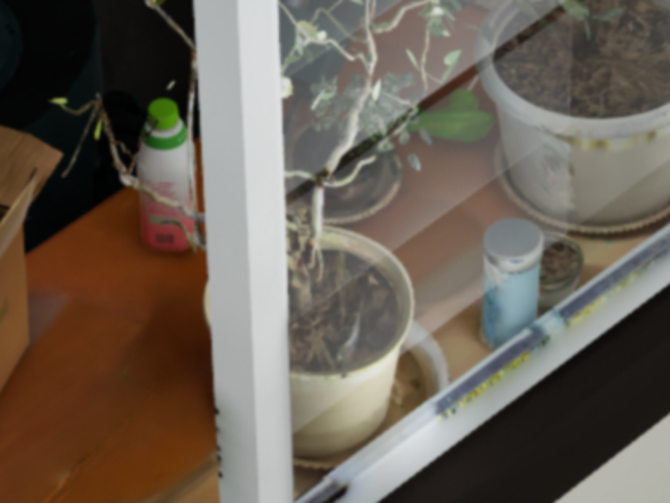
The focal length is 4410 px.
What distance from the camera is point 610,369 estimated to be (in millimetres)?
4619

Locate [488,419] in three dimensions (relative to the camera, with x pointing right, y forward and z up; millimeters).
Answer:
(159, 4572, -174)

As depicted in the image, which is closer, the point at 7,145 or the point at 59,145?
the point at 7,145

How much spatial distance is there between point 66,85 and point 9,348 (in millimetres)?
669

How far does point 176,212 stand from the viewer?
4672mm

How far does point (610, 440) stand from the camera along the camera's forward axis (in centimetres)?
467.4

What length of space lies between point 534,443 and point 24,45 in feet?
3.22

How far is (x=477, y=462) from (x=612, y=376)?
0.612ft

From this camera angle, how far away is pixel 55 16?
5.25 meters

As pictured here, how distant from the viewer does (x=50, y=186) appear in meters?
5.21

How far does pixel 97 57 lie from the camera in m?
5.25

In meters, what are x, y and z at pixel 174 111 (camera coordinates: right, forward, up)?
(-0.167, 4.602, 0.146)

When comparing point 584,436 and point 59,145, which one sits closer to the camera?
point 584,436

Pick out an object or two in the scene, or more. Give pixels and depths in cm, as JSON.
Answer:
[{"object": "potted tree", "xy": [154, 0], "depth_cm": 430.9}]

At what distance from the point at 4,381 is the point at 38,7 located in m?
0.81

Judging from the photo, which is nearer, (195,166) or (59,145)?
(195,166)

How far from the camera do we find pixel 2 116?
5.13 metres

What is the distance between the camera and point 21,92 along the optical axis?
5160mm
